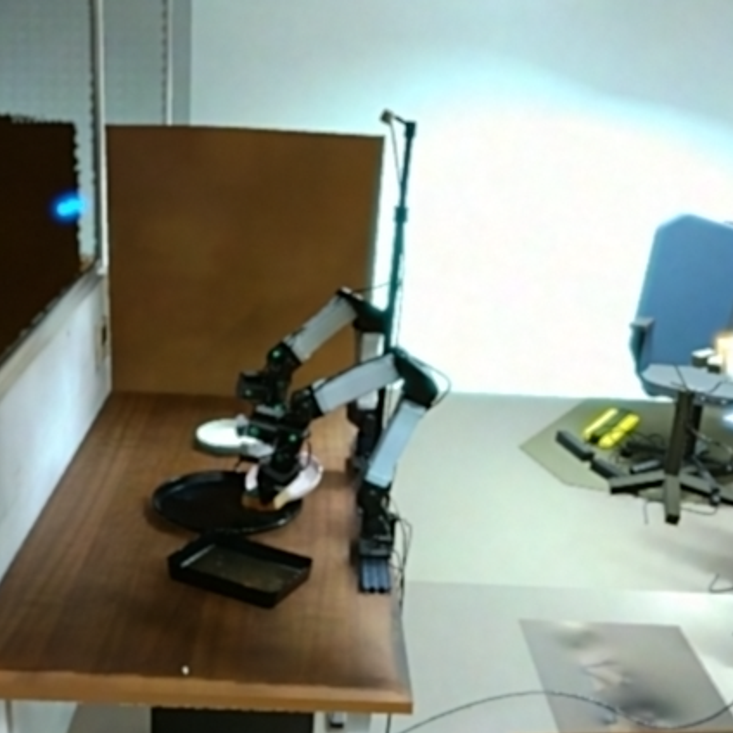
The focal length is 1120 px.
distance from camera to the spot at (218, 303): 3.35 metres.
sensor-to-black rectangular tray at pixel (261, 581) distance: 2.27 metres.
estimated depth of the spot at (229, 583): 2.19 metres.
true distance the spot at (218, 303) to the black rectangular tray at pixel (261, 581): 1.27 metres.
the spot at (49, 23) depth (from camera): 2.66 metres.
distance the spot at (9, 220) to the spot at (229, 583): 0.89 metres.
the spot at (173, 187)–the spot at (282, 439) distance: 1.17 metres.
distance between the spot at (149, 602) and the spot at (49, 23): 1.38 metres.
